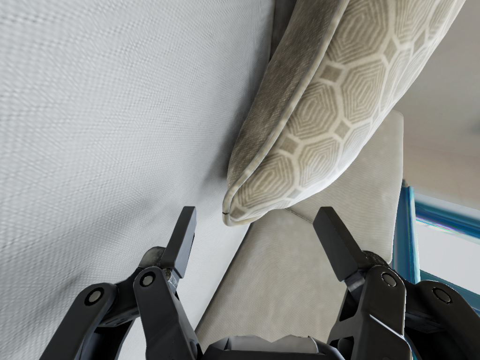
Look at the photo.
1. how far to the beige pillow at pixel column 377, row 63 from the fingertips
(Unit: centimeters)
13.4 cm
2. am i left of the spot at pixel column 286, row 48
Yes or no?
Yes
3. Are my fingertips within 6.7 cm of the spot at pixel column 248, row 14? Yes or no?
No
